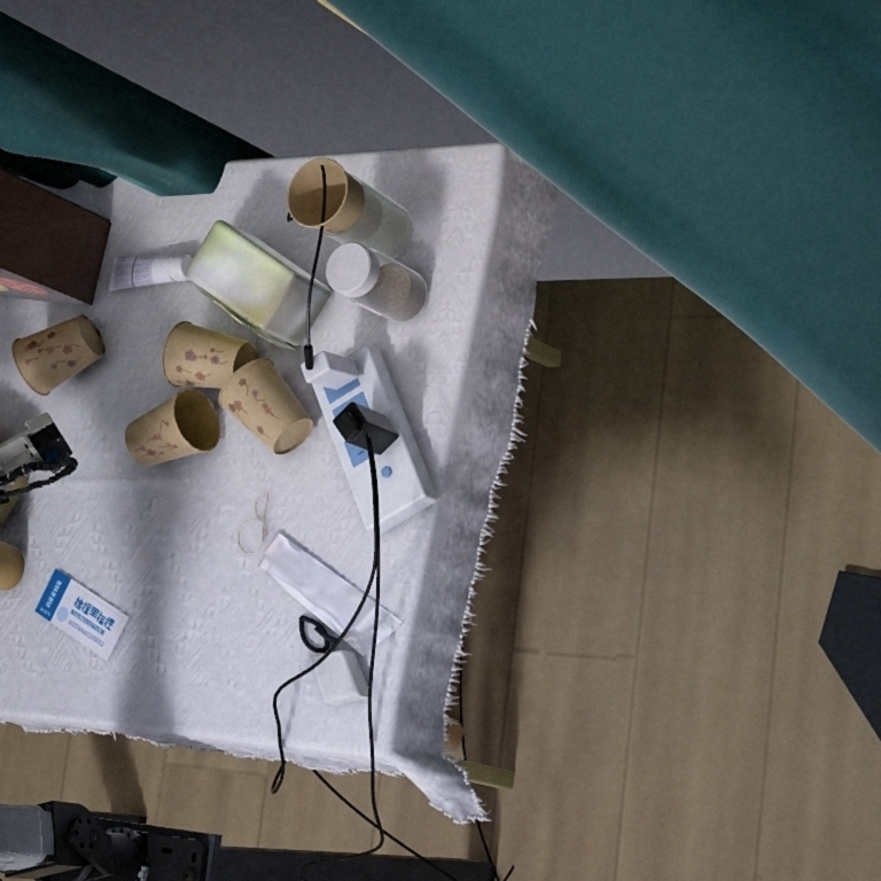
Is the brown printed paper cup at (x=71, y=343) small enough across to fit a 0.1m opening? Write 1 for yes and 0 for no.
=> 1
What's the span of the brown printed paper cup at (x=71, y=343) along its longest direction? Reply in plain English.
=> The span of the brown printed paper cup at (x=71, y=343) along its longest direction is 0.10m.
